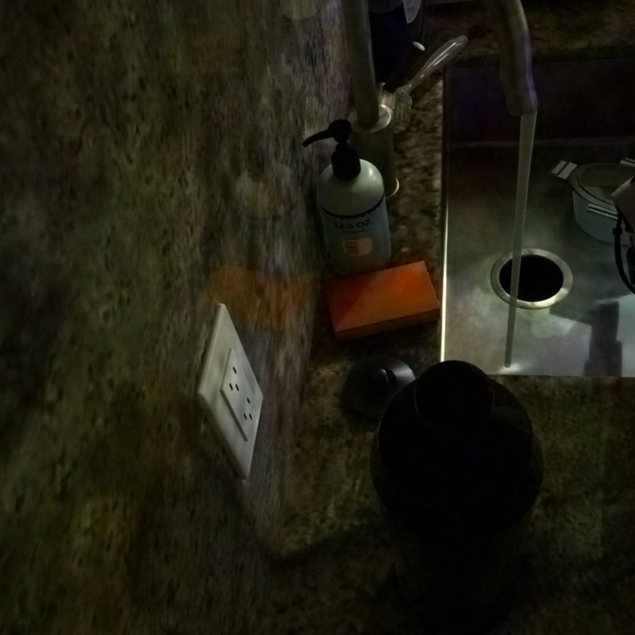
camera to the dark bottle at (474, 482) distance pls 37.5 cm.
Give an estimate of the distance between the dark bottle at (474, 482) and the point at (410, 195). 52.9 cm.
What distance is there between the soap bottle at (360, 216) and the point at (613, 495)? 33.6 cm.
Let me check the distance from the point at (238, 500) to the orange sponge at (410, 291). 32.2 cm.
Tell me: the orange sponge at (410, 291) or the point at (433, 420), which is nearer the camera? The point at (433, 420).
Which of the two, the soap bottle at (360, 216) or the point at (613, 495), is further from the camera? The soap bottle at (360, 216).
